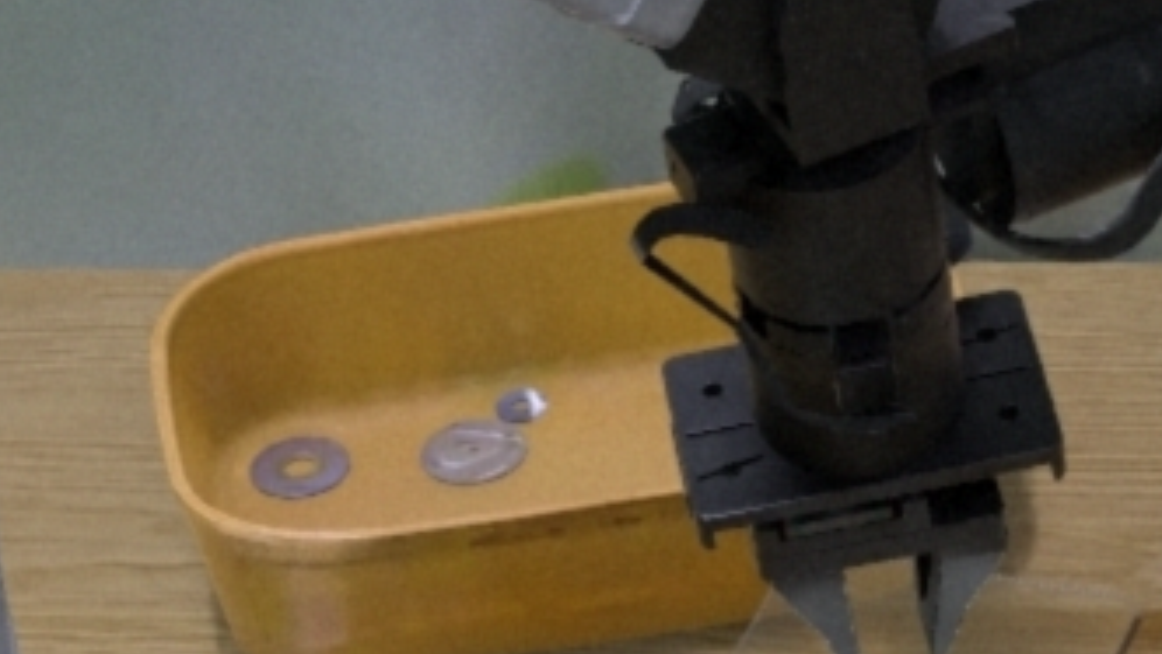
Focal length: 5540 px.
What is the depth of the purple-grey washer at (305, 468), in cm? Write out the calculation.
Actual span ≈ 3.2 cm
Edges: (248, 468), (350, 468)
Apparent span = 350 − 248 = 102 px
Depth = focal length × actual span ÷ apparent span = 5540 × 3.2 ÷ 102 = 173.8 cm
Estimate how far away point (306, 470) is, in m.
1.748
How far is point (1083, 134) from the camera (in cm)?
142.3
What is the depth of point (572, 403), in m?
1.765
